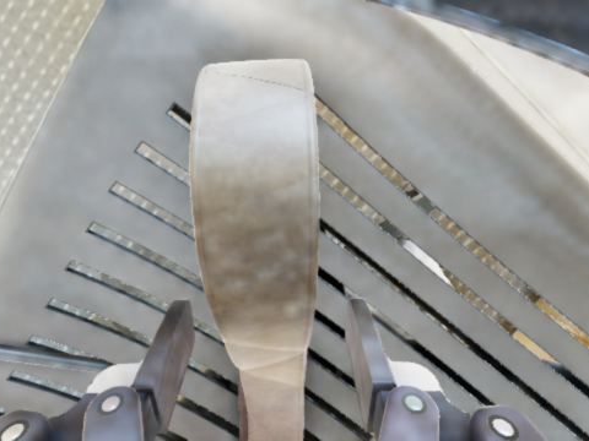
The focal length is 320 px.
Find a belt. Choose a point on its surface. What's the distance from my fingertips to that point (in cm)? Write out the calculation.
Where the fingertips would meet: at (270, 312), depth ≈ 12.8 cm
Belt: at (238, 139), depth ≈ 9.2 cm
Ahead = object depth − fingertip depth = 9.2 − 12.8 = -3.6 cm
Right of the fingertips ≈ -0.8 cm
Down from the fingertips ≈ -6.0 cm
Total distance = √(ahead² + right² + down²) = √((-3.6)² + (-0.8)² + (-6.0)²) = 7.0 cm
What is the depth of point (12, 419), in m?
0.07
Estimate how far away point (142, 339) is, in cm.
63.7
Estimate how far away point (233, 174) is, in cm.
9.1
